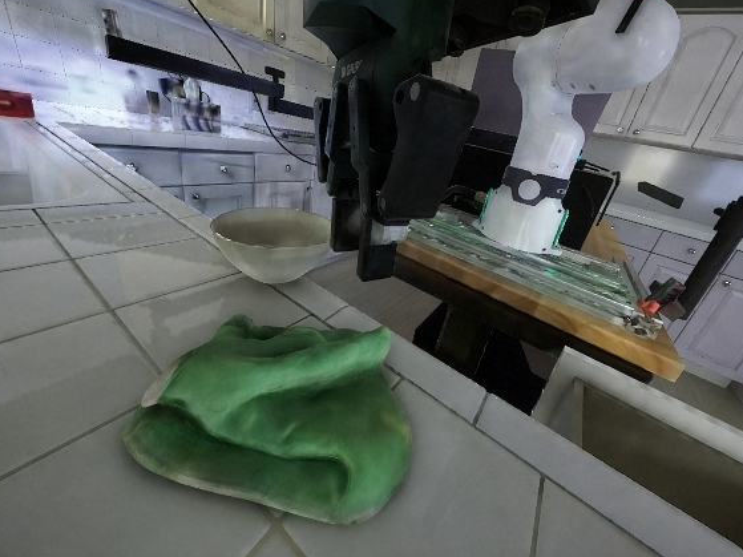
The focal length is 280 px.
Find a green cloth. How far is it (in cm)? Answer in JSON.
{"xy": [299, 388], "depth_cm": 17.6}
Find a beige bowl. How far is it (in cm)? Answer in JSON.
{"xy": [259, 234], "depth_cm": 34.7}
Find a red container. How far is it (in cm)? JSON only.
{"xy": [3, 97], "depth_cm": 76.2}
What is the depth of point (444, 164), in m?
0.119
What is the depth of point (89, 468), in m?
0.138
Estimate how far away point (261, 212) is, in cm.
34.9
